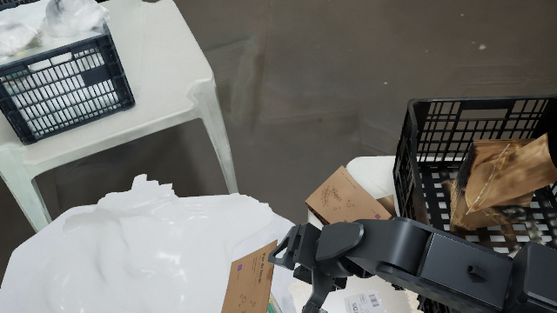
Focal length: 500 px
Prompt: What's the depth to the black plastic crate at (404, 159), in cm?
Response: Approximately 118 cm

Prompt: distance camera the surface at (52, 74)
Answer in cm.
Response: Approximately 129 cm

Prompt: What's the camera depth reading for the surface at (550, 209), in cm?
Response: Approximately 120 cm

